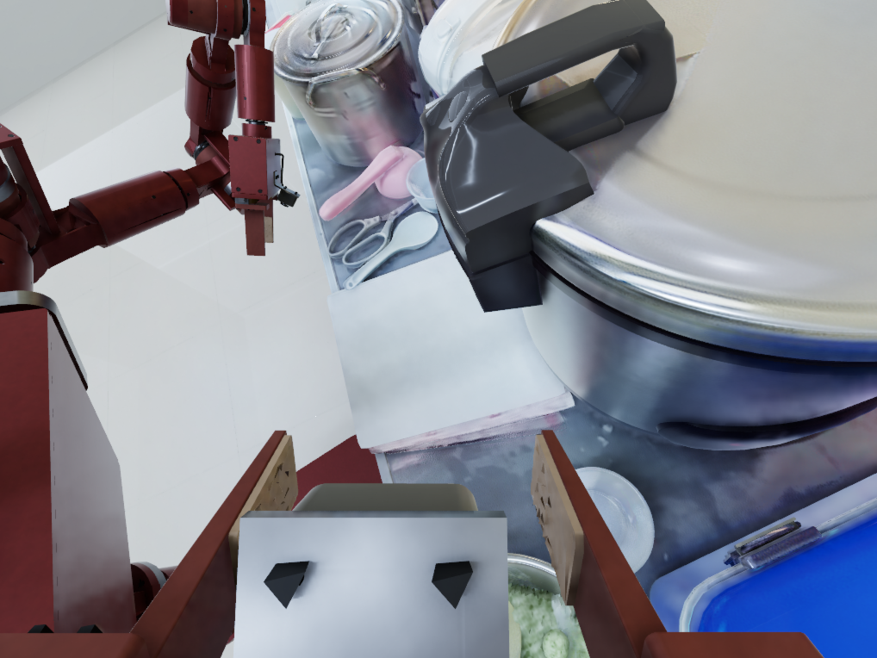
(1) how far r the fingers from pixel <516, 196>
[inches]
Solution: 6.4 in
(2) Give the horizontal offset in the image from the fingertips to pixel <407, 438>. [inches]
Solution: 1.0 in to the left
(3) Is pixel <407, 438> beyond where the jaws end up after a 6.6 in advance along their pointing direction? (Y/N)
Solution: Y
